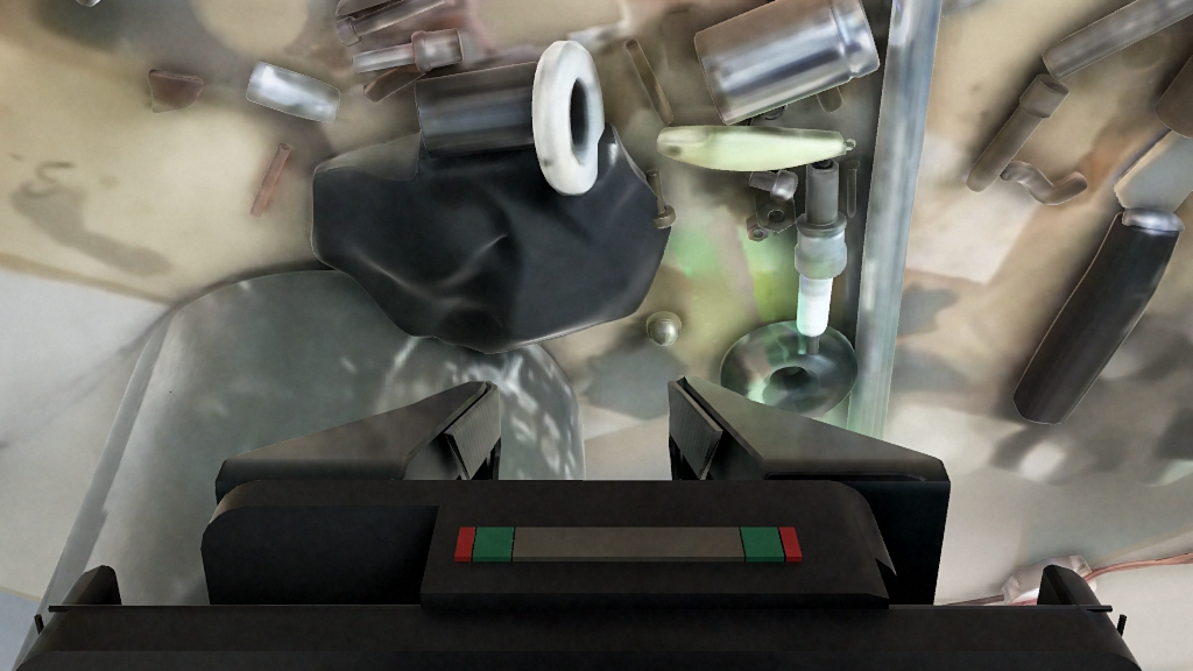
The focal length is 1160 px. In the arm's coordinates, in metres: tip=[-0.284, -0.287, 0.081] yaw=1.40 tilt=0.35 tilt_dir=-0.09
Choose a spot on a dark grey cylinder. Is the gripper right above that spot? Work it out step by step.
Dark grey cylinder: at (499, 119)
Spot straight below the gripper: (576, 23)
Gap right in the image ≈ -0.021 m
Gap up in the image ≈ -0.015 m
Image right, in the arm's axes = (cos(yaw), sin(yaw)) = (cos(1.40), sin(1.40)) = (0.170, 0.985)
Image up, in the arm's axes = (-sin(yaw), cos(yaw)) = (-0.985, 0.170)
Move = gap right × image right + gap up × image up = -0.021 × (0.170, 0.985) + (-0.015) × (-0.985, 0.170) = (0.011, -0.023) m
Goal = tip + move = (-0.284, -0.287) + (0.011, -0.023) = (-0.273, -0.310) m
Length of the move = √(0.011² + (-0.023)²) = 0.025 m
Lined up (within 0.02 m)? 0.025 ≥ 0.02, so no
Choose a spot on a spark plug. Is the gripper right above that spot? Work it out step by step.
Spark plug: at (812, 312)
Spot straight below the gripper: (576, 23)
Gap right in the image ≈ 0.072 m
Gap up in the image ≈ -0.092 m
Image right, in the arm's axes = (cos(yaw), sin(yaw)) = (cos(1.40), sin(1.40)) = (0.170, 0.985)
Image up, in the arm's axes = (-sin(yaw), cos(yaw)) = (-0.985, 0.170)
Move = gap right × image right + gap up × image up = 0.072 × (0.170, 0.985) + (-0.092) × (-0.985, 0.170) = (0.103, 0.055) m
Goal = tip + move = (-0.284, -0.287) + (0.103, 0.055) = (-0.181, -0.232) m
Length of the move = √(0.103² + 0.055²) = 0.117 m
Lined up (within 0.02 m)? 0.117 ≥ 0.02, so no
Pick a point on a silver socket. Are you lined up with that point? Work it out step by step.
Silver socket: at (832, 40)
Spot straight below the gripper: (576, 23)
Gap right in the image ≈ 0.061 m
Gap up in the image ≈ 0.009 m
Image right, in the arm's axes = (cos(yaw), sin(yaw)) = (cos(1.40), sin(1.40)) = (0.170, 0.985)
Image up, in the arm's axes = (-sin(yaw), cos(yaw)) = (-0.985, 0.170)
Move = gap right × image right + gap up × image up = 0.061 × (0.170, 0.985) + 0.009 × (-0.985, 0.170) = (0.002, 0.062) m
Goal = tip + move = (-0.284, -0.287) + (0.002, 0.062) = (-0.282, -0.225) m
Length of the move = √(0.002² + 0.062²) = 0.062 m
Lined up (within 0.02 m)? 0.062 ≥ 0.02, so no
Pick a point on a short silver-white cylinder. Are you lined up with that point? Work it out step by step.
Short silver-white cylinder: at (282, 98)
Spot straight below the gripper: (576, 23)
Gap right in the image ≈ -0.078 m
Gap up in the image ≈ -0.016 m
Image right, in the arm's axes = (cos(yaw), sin(yaw)) = (cos(1.40), sin(1.40)) = (0.170, 0.985)
Image up, in the arm's axes = (-sin(yaw), cos(yaw)) = (-0.985, 0.170)
Move = gap right × image right + gap up × image up = -0.078 × (0.170, 0.985) + (-0.016) × (-0.985, 0.170) = (0.002, -0.080) m
Goal = tip + move = (-0.284, -0.287) + (0.002, -0.080) = (-0.282, -0.367) m
Length of the move = √(0.002² + (-0.080)²) = 0.080 m
Lined up (within 0.02 m)? 0.080 ≥ 0.02, so no
